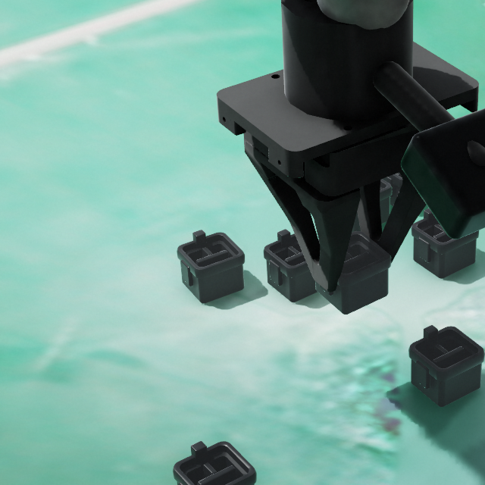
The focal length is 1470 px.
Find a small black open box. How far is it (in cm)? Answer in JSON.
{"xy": [218, 255], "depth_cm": 80.4}
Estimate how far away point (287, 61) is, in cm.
62.9
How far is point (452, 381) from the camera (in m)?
0.725
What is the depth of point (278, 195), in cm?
67.6
